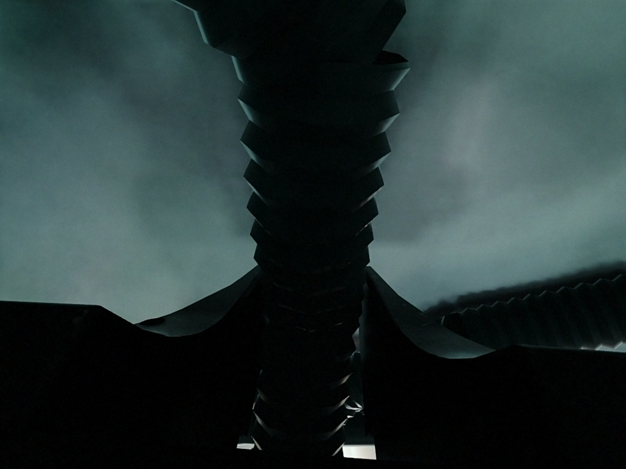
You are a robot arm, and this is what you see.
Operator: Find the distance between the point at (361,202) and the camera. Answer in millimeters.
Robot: About 75 mm.
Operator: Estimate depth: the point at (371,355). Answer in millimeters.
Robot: About 106 mm.
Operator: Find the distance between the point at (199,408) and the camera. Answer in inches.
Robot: About 2.8 in.
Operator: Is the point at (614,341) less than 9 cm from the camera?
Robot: Nope.
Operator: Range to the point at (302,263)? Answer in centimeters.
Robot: About 8.4 cm.
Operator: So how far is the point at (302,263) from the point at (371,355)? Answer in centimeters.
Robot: About 4.4 cm.
